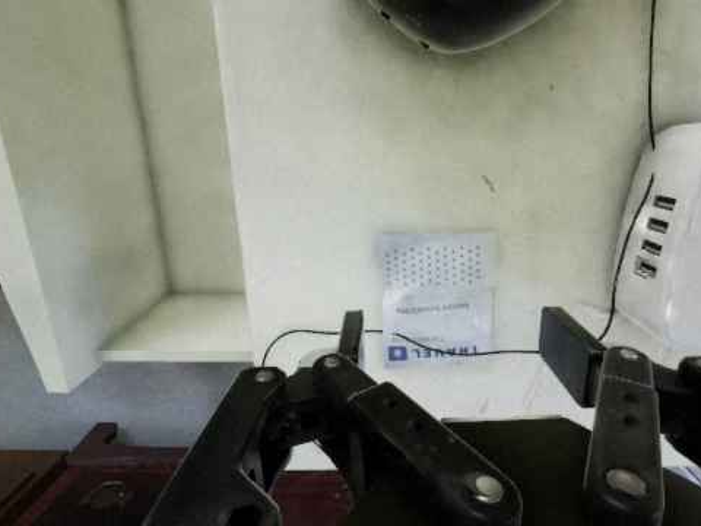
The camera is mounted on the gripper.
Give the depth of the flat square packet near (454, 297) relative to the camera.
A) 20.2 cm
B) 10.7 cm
A) 20.2 cm

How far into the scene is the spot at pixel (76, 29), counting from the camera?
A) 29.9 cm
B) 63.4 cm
A) 29.9 cm

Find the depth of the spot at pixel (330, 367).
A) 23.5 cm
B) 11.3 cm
B) 11.3 cm

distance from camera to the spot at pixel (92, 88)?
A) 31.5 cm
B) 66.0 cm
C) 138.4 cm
A) 31.5 cm

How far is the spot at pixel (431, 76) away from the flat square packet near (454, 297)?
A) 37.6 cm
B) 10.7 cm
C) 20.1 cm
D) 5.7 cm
B) 10.7 cm

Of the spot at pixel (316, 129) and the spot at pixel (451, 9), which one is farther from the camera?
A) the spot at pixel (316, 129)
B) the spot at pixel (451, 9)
A) the spot at pixel (316, 129)

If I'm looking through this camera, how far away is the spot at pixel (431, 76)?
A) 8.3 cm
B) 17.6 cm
B) 17.6 cm

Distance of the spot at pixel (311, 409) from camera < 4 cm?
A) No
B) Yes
A) No

